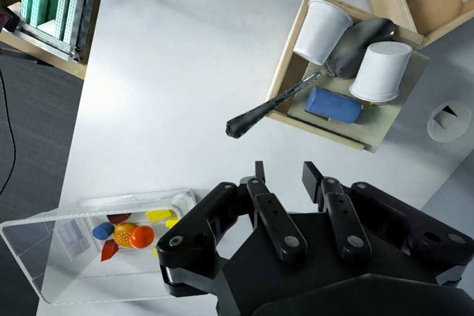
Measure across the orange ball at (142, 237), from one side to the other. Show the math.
Physical size: about 5.0 cm
Edges: (134, 229), (149, 244)
Size in pixels = sqrt((149 - 134)^2 + (244 - 229)^2) = 21 px
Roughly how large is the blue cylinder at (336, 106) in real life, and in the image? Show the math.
Physical size: about 6.2 cm
Edges: (308, 98), (359, 114)
Size in pixels = sqrt((359 - 308)^2 + (114 - 98)^2) = 53 px
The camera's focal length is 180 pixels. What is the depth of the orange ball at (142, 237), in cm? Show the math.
Depth = focal length * physical size / size in pixels = 180 * 5.0 / 21 = 42.9 cm
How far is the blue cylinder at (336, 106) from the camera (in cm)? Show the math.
Depth = focal length * physical size / size in pixels = 180 * 6.2 / 53 = 21.1 cm
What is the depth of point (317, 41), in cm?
18.1
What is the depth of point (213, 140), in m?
0.38
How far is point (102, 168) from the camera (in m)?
0.41
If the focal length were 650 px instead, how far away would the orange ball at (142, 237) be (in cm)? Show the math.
Depth = focal length * physical size / size in pixels = 650 * 5.0 / 21 = 154.8 cm
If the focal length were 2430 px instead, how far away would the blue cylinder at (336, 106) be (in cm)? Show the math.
Depth = focal length * physical size / size in pixels = 2430 * 6.2 / 53 = 284.3 cm
